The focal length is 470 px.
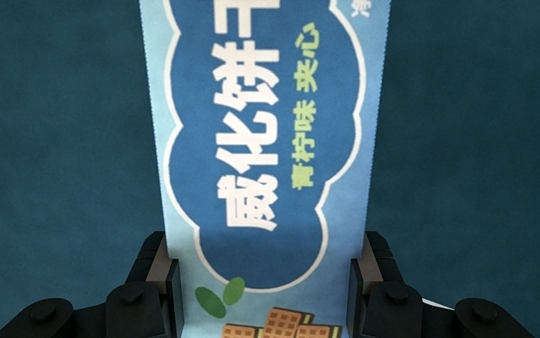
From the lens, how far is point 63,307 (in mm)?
109

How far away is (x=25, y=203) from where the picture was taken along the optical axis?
0.251 metres

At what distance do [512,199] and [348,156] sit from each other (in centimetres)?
17.5

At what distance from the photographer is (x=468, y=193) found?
0.819 ft

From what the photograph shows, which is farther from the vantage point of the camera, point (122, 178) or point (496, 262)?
point (496, 262)

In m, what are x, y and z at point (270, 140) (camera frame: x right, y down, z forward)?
(0.000, -0.007, 0.114)

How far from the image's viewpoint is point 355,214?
0.123m

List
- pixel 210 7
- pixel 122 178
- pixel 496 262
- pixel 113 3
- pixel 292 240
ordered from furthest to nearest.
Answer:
pixel 496 262, pixel 122 178, pixel 113 3, pixel 292 240, pixel 210 7

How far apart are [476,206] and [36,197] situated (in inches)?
9.19

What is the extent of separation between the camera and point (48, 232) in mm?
258

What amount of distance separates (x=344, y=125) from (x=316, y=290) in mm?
48

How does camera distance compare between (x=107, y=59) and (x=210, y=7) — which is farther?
(x=107, y=59)

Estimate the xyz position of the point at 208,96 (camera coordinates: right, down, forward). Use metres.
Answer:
(-0.014, -0.017, 0.110)

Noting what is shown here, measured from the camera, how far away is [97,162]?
24.2 centimetres

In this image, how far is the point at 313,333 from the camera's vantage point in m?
0.138

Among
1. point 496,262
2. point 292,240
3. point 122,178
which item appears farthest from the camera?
point 496,262

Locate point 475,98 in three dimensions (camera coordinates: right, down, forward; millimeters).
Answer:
(100, -34, 230)

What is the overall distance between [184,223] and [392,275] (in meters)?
0.057

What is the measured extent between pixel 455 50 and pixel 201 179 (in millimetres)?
156

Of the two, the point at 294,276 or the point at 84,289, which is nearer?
the point at 294,276

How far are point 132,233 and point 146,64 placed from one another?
16.9cm

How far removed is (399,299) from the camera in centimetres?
10.9

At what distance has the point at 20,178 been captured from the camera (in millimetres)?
246
